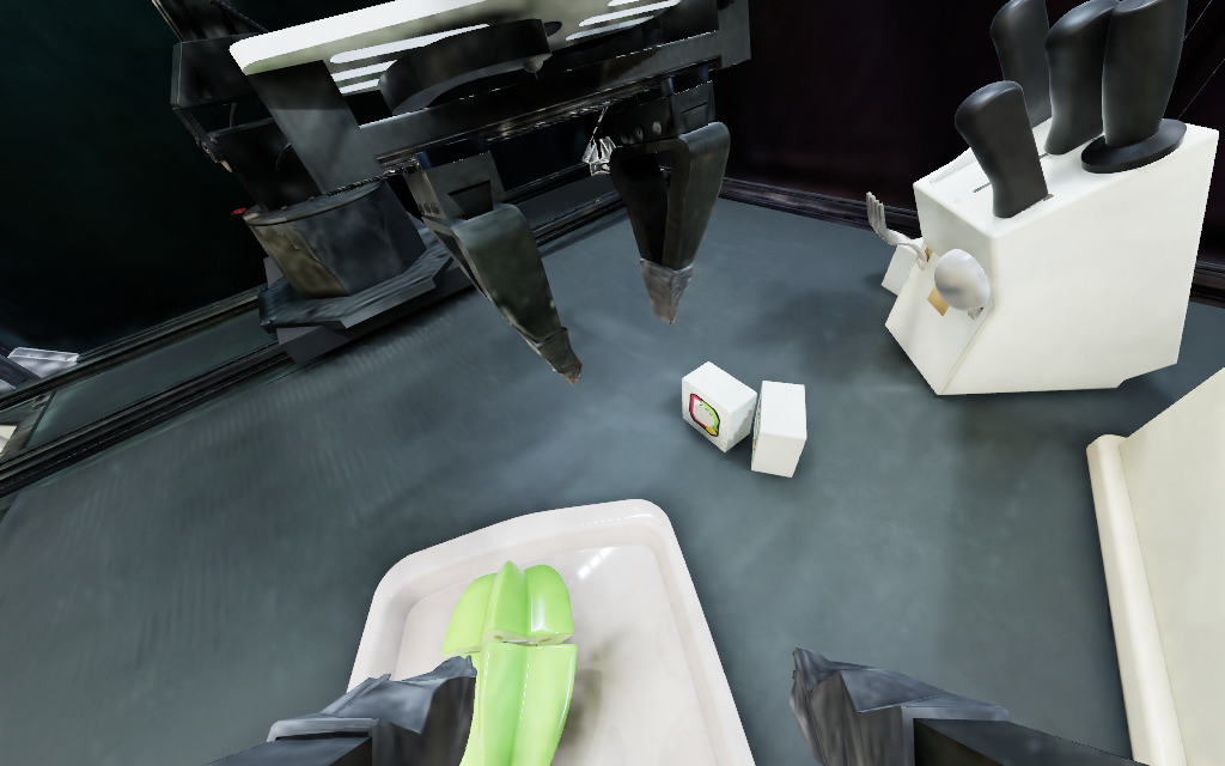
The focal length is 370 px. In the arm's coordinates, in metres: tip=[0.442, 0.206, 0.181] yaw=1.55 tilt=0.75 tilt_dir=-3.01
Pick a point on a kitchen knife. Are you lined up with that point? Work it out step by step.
Kitchen knife: pixel (1017, 186)
Where the gripper would land if lowered straight down: (659, 715)
Error right in the image ≈ 0.166 m
Error up in the image ≈ 0.154 m
Image right, in the arm's axes = (cos(yaw), sin(yaw)) = (cos(1.55), sin(1.55)) = (0.021, 1.000)
Image up, in the arm's axes = (-sin(yaw), cos(yaw)) = (-1.000, 0.021)
Move = error right × image right + error up × image up = 0.166 × (0.021, 1.000) + 0.154 × (-1.000, 0.021) = (-0.151, 0.169) m
New position = tip + move = (0.442, 0.206) + (-0.151, 0.169) = (0.291, 0.375) m
Length of the move = √((-0.151)² + 0.169²) = 0.227 m
Lined up (within 0.02 m)? 0.227 ≥ 0.02, so no
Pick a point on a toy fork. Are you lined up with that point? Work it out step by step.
Toy fork: pixel (879, 228)
Where the gripper would land if lowered straight down: (659, 715)
Error right in the image ≈ 0.151 m
Error up in the image ≈ 0.207 m
Image right, in the arm's axes = (cos(yaw), sin(yaw)) = (cos(1.55), sin(1.55)) = (0.021, 1.000)
Image up, in the arm's axes = (-sin(yaw), cos(yaw)) = (-1.000, 0.021)
Move = error right × image right + error up × image up = 0.151 × (0.021, 1.000) + 0.207 × (-1.000, 0.021) = (-0.204, 0.155) m
New position = tip + move = (0.442, 0.206) + (-0.204, 0.155) = (0.238, 0.361) m
Length of the move = √((-0.204)² + 0.155²) = 0.256 m
Lined up (within 0.02 m)? 0.256 ≥ 0.02, so no
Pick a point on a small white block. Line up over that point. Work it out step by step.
Small white block: pixel (735, 405)
Where the gripper would land if lowered straight down: (659, 715)
Error right in the image ≈ 0.053 m
Error up in the image ≈ 0.123 m
Image right, in the arm's axes = (cos(yaw), sin(yaw)) = (cos(1.55), sin(1.55)) = (0.021, 1.000)
Image up, in the arm's axes = (-sin(yaw), cos(yaw)) = (-1.000, 0.021)
Move = error right × image right + error up × image up = 0.053 × (0.021, 1.000) + 0.123 × (-1.000, 0.021) = (-0.122, 0.056) m
New position = tip + move = (0.442, 0.206) + (-0.122, 0.056) = (0.320, 0.262) m
Length of the move = √((-0.122)² + 0.056²) = 0.134 m
Already lined up (within 0.02 m)? 0.134 ≥ 0.02, so no
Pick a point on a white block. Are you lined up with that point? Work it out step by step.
White block: pixel (779, 444)
Where the gripper would land if lowered straight down: (659, 715)
Error right in the image ≈ 0.071 m
Error up in the image ≈ 0.101 m
Image right, in the arm's axes = (cos(yaw), sin(yaw)) = (cos(1.55), sin(1.55)) = (0.021, 1.000)
Image up, in the arm's axes = (-sin(yaw), cos(yaw)) = (-1.000, 0.021)
Move = error right × image right + error up × image up = 0.071 × (0.021, 1.000) + 0.101 × (-1.000, 0.021) = (-0.100, 0.073) m
New position = tip + move = (0.442, 0.206) + (-0.100, 0.073) = (0.342, 0.279) m
Length of the move = √((-0.100)² + 0.073²) = 0.124 m
Lined up (within 0.02 m)? 0.124 ≥ 0.02, so no
